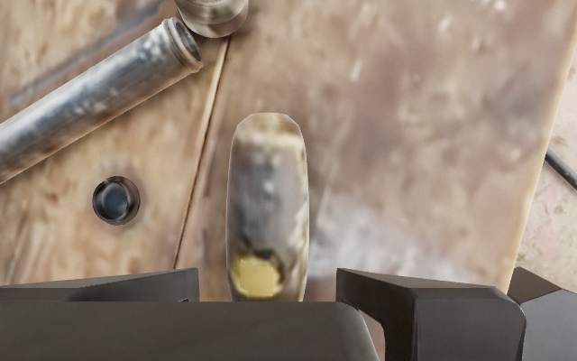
Along the gripper's pointing direction, the metal pipe at (45, 134) lies ahead of the fingertips by 4 cm.
Relative to the jaws, the side-to-side position of the small black cap at (113, 208) is 8 cm to the left.
Point (4, 137) is positioned to the gripper's left.
The left/right gap between the gripper fingers and point (392, 69) measures 5 cm to the right.
The straight-line distance between the gripper tips and point (107, 14) is 16 cm.
The along-axis distance from the fingertips to the small black cap at (113, 208) works out to 4 cm.
Point (4, 137) lies ahead of the gripper tips, along the gripper axis, by 4 cm.
